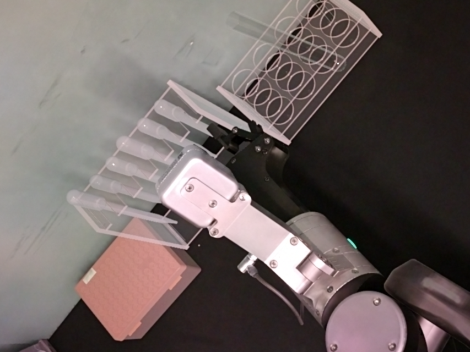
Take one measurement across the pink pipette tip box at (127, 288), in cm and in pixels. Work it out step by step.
True size ≈ 11.6 cm
Edge pixels: (99, 321), (166, 245)
Size in pixels = √((166 - 99)² + (321 - 245)²) = 101 px
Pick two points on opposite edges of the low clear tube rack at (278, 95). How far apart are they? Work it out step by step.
True size ≈ 15.6 cm
Edge pixels: (249, 119), (349, 1)
Size in pixels = √((349 - 249)² + (119 - 1)²) = 155 px
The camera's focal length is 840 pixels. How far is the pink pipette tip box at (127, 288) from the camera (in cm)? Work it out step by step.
Distance = focal length × true size / size in pixels = 840 × 11.6 / 101 = 96.5 cm
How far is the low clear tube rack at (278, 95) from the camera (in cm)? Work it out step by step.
Distance = focal length × true size / size in pixels = 840 × 15.6 / 155 = 84.5 cm
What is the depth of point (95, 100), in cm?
77.9
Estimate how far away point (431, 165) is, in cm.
85.0
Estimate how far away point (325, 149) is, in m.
0.905
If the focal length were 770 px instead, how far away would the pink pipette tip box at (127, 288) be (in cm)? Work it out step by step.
Distance = focal length × true size / size in pixels = 770 × 11.6 / 101 = 88.4 cm
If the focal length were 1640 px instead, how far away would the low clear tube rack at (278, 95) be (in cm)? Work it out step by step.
Distance = focal length × true size / size in pixels = 1640 × 15.6 / 155 = 165.1 cm
